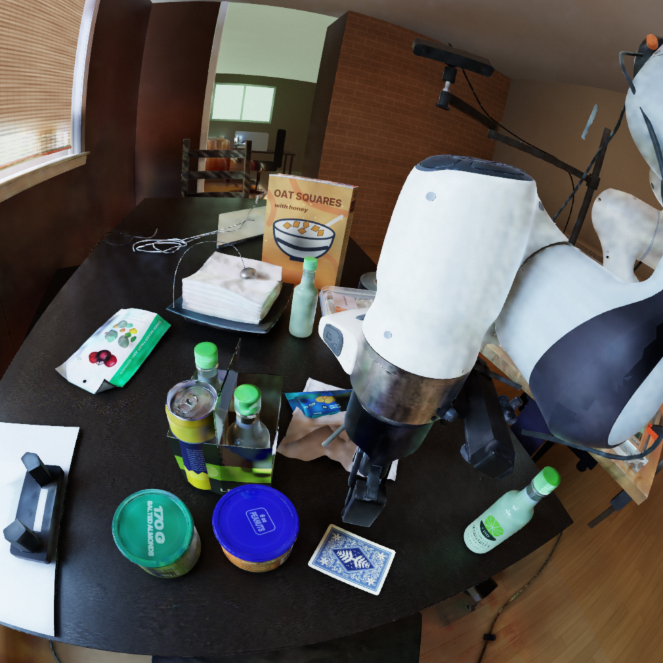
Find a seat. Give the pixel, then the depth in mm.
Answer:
(236, 174), 1710 mm

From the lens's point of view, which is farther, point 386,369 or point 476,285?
point 386,369

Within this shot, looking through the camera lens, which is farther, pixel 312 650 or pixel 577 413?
pixel 312 650

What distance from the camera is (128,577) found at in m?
0.23

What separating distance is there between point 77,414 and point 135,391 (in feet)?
0.35

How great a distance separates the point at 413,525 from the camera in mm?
362

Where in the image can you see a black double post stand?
(37, 511)

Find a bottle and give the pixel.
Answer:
(300, 305)

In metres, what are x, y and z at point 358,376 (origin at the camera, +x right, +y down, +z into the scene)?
(0.020, 0.032, 0.233)

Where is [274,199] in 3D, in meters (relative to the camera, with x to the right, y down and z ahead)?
(-0.127, -0.294, 0.684)

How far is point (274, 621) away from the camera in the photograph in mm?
240

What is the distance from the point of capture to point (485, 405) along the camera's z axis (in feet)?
0.78

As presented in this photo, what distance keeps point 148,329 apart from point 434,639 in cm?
120.6

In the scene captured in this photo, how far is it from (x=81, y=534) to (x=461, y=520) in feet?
1.60

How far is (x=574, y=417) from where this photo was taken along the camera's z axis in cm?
13.1

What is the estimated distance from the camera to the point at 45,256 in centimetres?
119.7

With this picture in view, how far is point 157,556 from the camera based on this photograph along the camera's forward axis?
0.736 ft

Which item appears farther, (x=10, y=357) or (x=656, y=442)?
(x=10, y=357)

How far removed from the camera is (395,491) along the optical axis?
40.4 centimetres

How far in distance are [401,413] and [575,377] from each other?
4.69 inches
